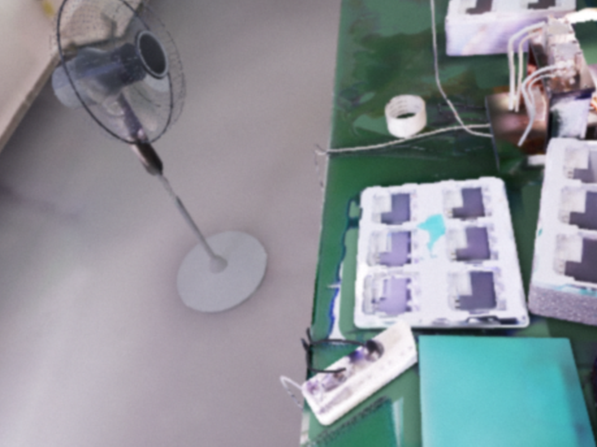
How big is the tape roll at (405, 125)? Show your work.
True size ≈ 8.6 cm
Opposite edges: (386, 118), (425, 113)
Apparent size = √((425 - 386)² + (118 - 113)²) = 39 px
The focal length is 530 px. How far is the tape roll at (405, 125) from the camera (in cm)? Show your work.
Distance from the camera = focal length · true size / apparent size = 530 · 8.6 / 39 = 116.9 cm
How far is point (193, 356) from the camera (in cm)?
190.9
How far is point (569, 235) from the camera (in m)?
0.849
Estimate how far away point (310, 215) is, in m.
2.187
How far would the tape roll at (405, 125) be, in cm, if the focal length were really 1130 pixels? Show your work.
Distance from the camera = focal length · true size / apparent size = 1130 · 8.6 / 39 = 249.2 cm
